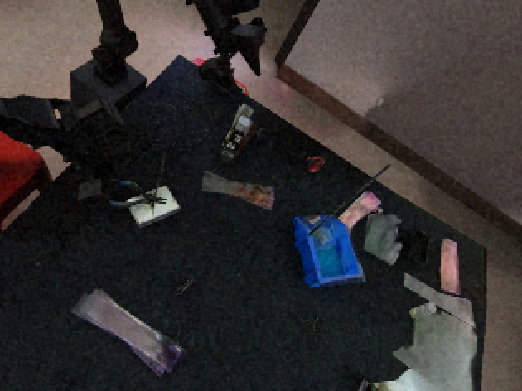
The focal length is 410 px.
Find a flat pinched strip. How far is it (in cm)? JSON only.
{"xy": [207, 181], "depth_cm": 106.1}
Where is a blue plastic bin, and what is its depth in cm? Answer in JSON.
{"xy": [345, 262], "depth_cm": 106.3}
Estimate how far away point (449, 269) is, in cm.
122.7
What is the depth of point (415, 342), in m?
1.056
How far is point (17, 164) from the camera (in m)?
1.189
